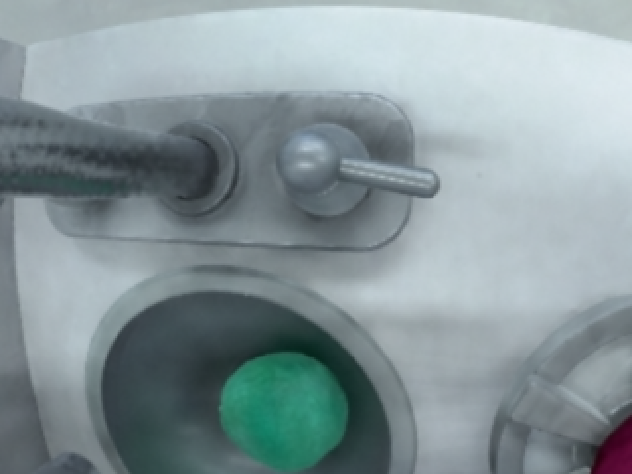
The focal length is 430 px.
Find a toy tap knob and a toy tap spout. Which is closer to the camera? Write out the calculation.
Toy tap knob: pixel (311, 174), depth ~ 9.5 cm
Toy tap spout: pixel (16, 157), depth ~ 5.3 cm
Compare the depths: 5.3 < 9.5
Closer to the camera: toy tap spout
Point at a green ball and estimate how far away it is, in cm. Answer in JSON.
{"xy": [295, 431], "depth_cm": 18.1}
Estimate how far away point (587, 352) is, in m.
0.156
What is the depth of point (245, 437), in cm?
18.0
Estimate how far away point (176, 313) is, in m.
0.202
